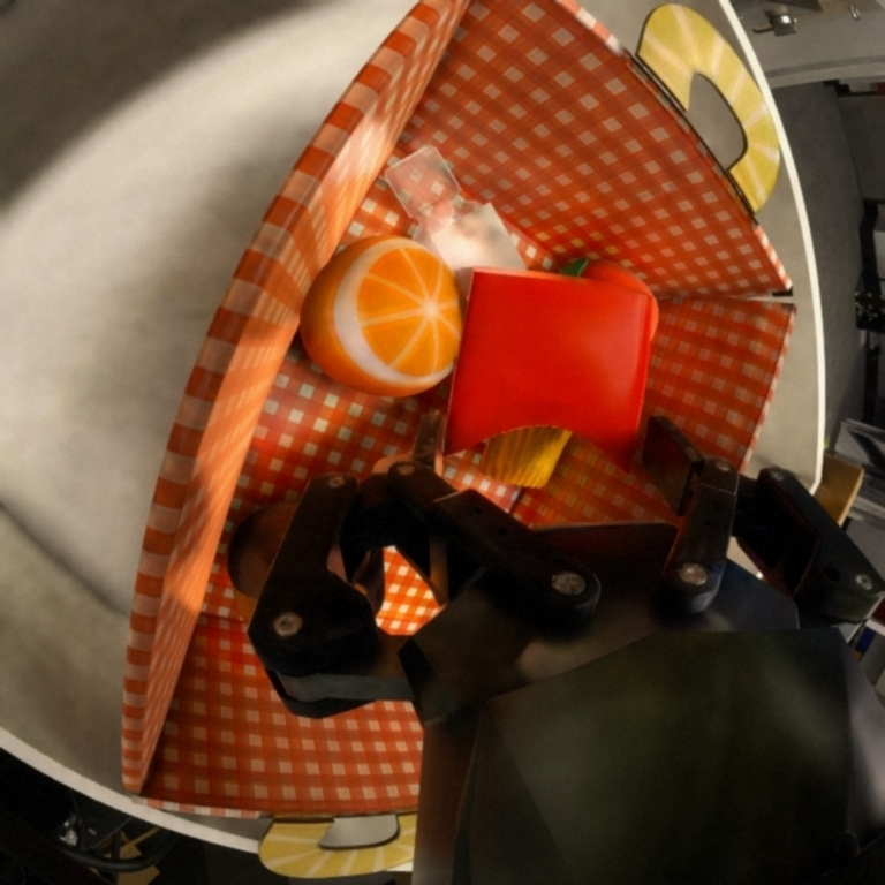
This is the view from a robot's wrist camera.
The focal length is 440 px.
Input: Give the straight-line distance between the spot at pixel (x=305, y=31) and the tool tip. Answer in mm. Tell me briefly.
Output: About 198 millimetres straight-line.
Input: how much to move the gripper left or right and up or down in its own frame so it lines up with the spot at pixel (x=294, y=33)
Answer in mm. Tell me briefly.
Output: The gripper should go 102 millimetres left and 169 millimetres up.
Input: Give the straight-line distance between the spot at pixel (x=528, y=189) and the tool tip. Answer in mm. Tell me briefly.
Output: About 94 millimetres straight-line.
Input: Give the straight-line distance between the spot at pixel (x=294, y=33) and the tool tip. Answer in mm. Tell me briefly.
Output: About 198 millimetres straight-line.
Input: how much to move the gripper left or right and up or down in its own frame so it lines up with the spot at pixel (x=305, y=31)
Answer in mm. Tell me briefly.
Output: Go 98 millimetres left and 170 millimetres up.
